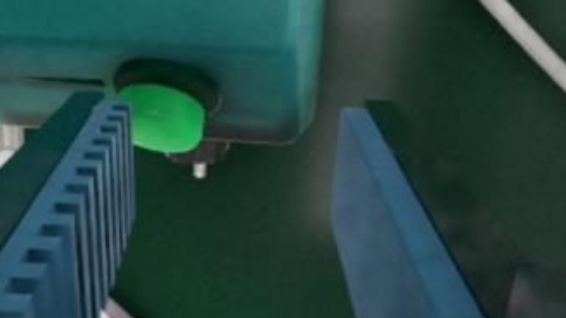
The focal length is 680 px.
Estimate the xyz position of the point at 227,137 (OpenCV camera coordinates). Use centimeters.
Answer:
(-1.0, -0.4, 12.8)

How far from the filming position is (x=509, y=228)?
170mm

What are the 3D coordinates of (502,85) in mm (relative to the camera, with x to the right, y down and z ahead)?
(49, -16, 161)

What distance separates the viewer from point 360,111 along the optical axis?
0.085m

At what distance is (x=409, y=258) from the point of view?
0.168ft

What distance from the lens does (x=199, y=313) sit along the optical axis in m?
0.188

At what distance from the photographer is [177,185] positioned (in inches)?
7.01

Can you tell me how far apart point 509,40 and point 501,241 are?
11.5cm

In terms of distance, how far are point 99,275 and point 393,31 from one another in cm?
11.1

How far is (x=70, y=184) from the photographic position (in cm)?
5.9

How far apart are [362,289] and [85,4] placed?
0.061m

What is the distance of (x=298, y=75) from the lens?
0.110 metres

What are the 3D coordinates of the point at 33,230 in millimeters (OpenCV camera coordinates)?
(-19, 5, 51)

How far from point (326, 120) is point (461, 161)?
0.109 feet

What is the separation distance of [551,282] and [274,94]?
7.7cm

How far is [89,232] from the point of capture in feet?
0.200

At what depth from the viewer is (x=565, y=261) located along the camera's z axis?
6.72 inches
